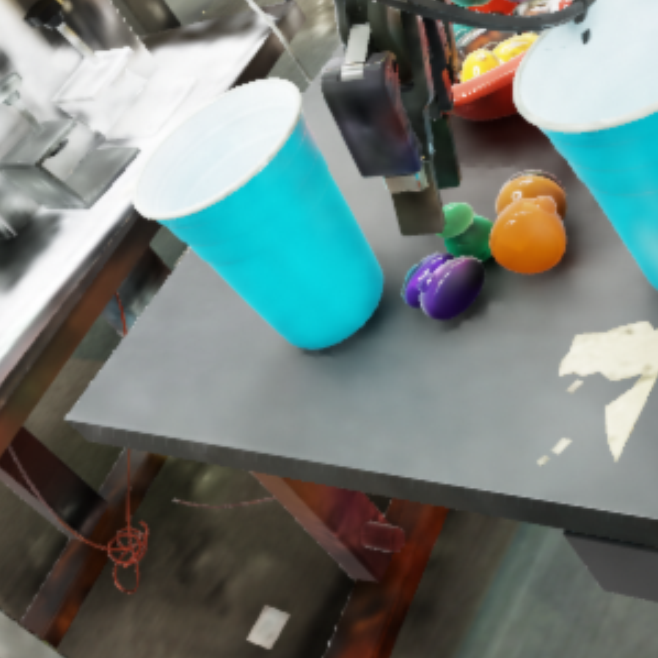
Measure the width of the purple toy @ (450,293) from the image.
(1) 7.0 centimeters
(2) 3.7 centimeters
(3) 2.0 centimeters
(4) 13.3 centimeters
(2)

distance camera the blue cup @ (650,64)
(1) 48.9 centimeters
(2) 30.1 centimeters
(1)

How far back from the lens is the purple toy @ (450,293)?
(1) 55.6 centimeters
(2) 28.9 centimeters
(1)

